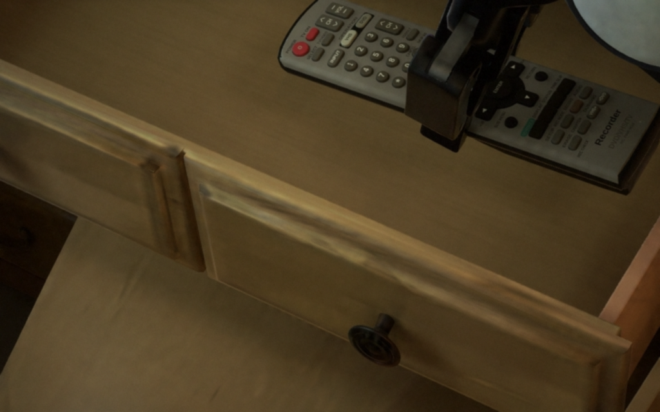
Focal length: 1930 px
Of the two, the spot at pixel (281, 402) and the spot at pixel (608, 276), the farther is the spot at pixel (281, 402).
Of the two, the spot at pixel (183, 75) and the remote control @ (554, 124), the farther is the spot at pixel (183, 75).
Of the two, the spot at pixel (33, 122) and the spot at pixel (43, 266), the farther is the spot at pixel (43, 266).
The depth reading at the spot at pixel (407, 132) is 1122 mm.
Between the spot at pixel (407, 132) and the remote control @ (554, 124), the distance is 198 mm.
